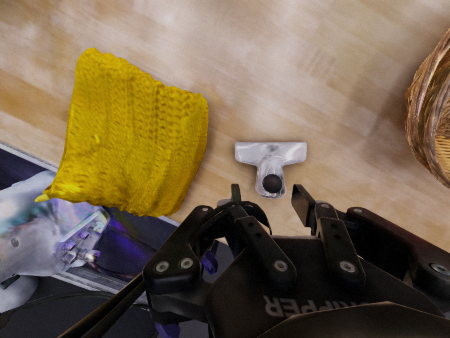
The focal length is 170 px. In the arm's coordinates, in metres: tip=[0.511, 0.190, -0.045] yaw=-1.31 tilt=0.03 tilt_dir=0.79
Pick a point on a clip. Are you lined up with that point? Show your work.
Clip: at (296, 152)
Going straight down, the gripper lands at: (259, 178)
Offset right in the picture ≈ 0.045 m
Offset up in the picture ≈ 0.028 m
Picture right, in the arm's axes = (cos(yaw), sin(yaw)) = (cos(-1.31), sin(-1.31)) = (0.258, -0.966)
Picture up, in the arm's axes = (-sin(yaw), cos(yaw)) = (0.966, 0.258)
Move = offset right · picture right + offset up · picture up = 0.045 · (0.258, -0.966) + 0.028 · (0.966, 0.258) = (0.039, -0.036) m
Target = tip + move = (0.511, 0.190) + (0.039, -0.036) = (0.550, 0.154) m
Distance to move = √(0.039² + (-0.036)²) = 0.053 m
Lined up (within 0.02 m)? 0.053 ≥ 0.02, so no
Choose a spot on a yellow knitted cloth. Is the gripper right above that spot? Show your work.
Yellow knitted cloth: at (137, 166)
Going straight down, the gripper lands at: (259, 178)
Offset right in the picture ≈ -0.136 m
Offset up in the picture ≈ 0.020 m
Picture right, in the arm's axes = (cos(yaw), sin(yaw)) = (cos(-1.31), sin(-1.31)) = (0.258, -0.966)
Picture up, in the arm's axes = (-sin(yaw), cos(yaw)) = (0.966, 0.258)
Move = offset right · picture right + offset up · picture up = -0.136 · (0.258, -0.966) + 0.020 · (0.966, 0.258) = (-0.016, 0.137) m
Target = tip + move = (0.511, 0.190) + (-0.016, 0.137) = (0.495, 0.327) m
Distance to move = √((-0.016)² + 0.137²) = 0.138 m
Lined up (within 0.02 m)? 0.138 ≥ 0.02, so no
